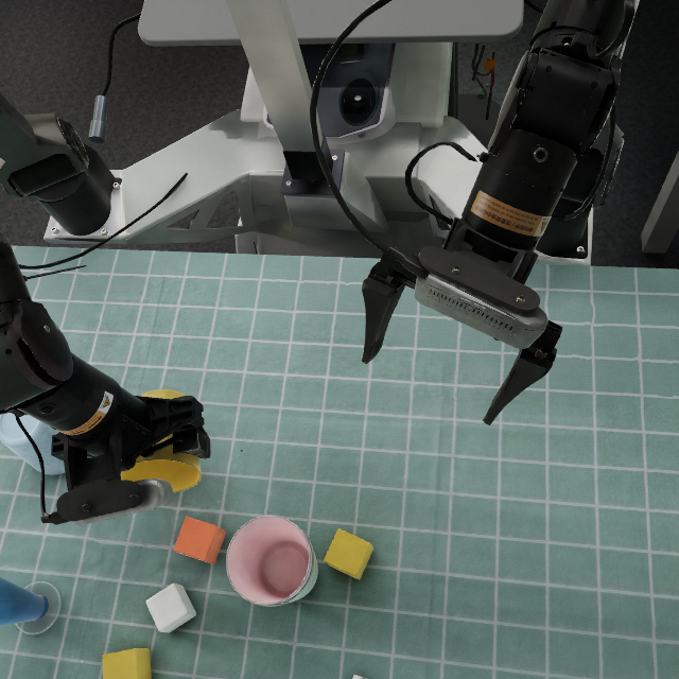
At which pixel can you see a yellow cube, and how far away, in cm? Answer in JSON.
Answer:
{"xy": [342, 552], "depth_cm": 71.4}

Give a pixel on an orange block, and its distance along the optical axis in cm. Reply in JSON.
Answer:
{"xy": [192, 532], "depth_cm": 74.1}

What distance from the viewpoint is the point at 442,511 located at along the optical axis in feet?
2.46

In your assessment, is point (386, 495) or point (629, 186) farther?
point (629, 186)

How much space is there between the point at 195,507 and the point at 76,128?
62.61 inches

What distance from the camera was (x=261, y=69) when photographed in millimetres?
772

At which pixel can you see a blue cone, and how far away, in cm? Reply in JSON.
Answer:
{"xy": [36, 609], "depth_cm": 73.8}

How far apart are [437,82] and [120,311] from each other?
564 mm

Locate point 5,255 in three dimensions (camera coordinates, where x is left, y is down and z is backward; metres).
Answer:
(0.242, -0.061, -0.541)

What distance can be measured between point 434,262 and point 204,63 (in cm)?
182.7

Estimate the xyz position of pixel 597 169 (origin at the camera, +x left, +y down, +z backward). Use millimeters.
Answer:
(-256, -169, -738)

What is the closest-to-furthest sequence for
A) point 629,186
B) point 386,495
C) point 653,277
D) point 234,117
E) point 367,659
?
1. point 367,659
2. point 386,495
3. point 653,277
4. point 234,117
5. point 629,186

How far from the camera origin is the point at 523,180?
1.613 ft

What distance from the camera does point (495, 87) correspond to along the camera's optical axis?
1.92m

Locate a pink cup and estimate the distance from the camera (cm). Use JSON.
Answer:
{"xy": [263, 570], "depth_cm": 73.1}

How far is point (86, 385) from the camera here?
1.876ft

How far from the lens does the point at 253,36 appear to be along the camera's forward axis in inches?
28.71

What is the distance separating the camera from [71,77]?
2139mm

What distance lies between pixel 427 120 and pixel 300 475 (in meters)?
0.56

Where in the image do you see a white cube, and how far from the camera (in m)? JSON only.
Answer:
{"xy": [173, 609], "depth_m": 0.721}

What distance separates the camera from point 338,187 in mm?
941
